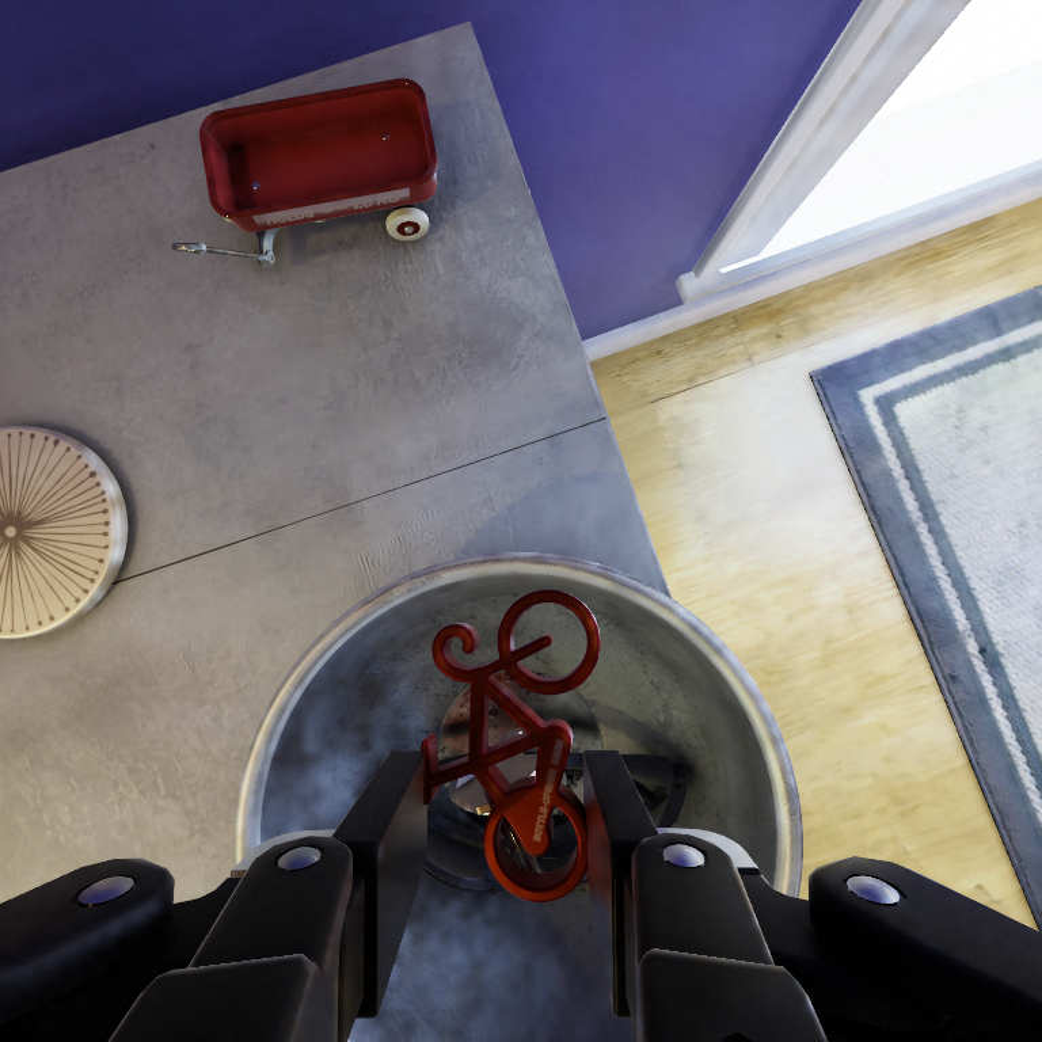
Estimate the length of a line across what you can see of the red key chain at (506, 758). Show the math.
True span ≈ 5.2 cm
Edges: (499, 884), (516, 601)
Span in pixels = √((516 - 499)² + (884 - 601)²) = 284 px
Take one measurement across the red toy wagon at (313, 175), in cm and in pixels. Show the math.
True span ≈ 10.1 cm
Edges: (209, 194), (436, 154)
Span in pixels = √((436 - 209)² + (194 - 154)²) = 230 px
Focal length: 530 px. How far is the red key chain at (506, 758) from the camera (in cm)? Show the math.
Distance from the camera = focal length · true span / span in pixels = 530 · 5.2 / 284 = 9.7 cm
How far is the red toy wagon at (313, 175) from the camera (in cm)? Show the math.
Distance from the camera = focal length · true span / span in pixels = 530 · 10.1 / 230 = 23.3 cm
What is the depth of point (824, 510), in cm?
102.2
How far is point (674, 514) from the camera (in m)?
1.023
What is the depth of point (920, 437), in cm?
102.2
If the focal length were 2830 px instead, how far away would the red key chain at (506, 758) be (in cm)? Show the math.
Distance from the camera = focal length · true span / span in pixels = 2830 · 5.2 / 284 = 51.8 cm
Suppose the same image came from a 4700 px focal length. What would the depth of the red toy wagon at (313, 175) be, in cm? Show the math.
Distance from the camera = focal length · true span / span in pixels = 4700 · 10.1 / 230 = 206.4 cm
